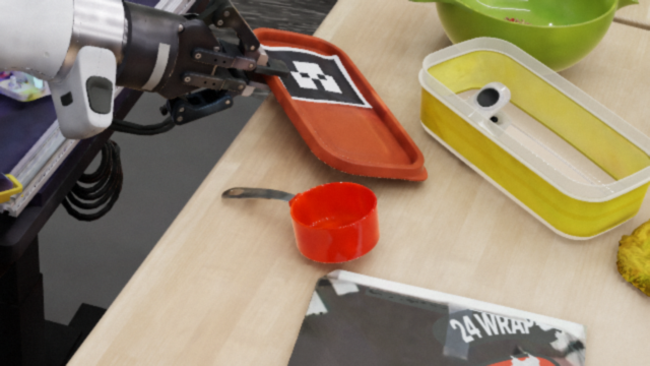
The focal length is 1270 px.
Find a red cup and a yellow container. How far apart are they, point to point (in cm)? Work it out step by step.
Red cup: at (352, 229), depth ≈ 103.1 cm
Yellow container: at (551, 167), depth ≈ 107.9 cm
Difference across the image ≈ 17.8 cm
Depth difference = 107.9 − 103.1 = 4.8 cm
Straight-line distance = √(difference across the image² + depth difference²) = √(17.8² + 4.8²) = 18.4 cm
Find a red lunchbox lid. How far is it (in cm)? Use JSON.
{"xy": [334, 84], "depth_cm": 124.4}
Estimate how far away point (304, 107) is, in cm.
118.5
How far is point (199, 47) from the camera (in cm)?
113.8
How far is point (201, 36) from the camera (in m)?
1.132
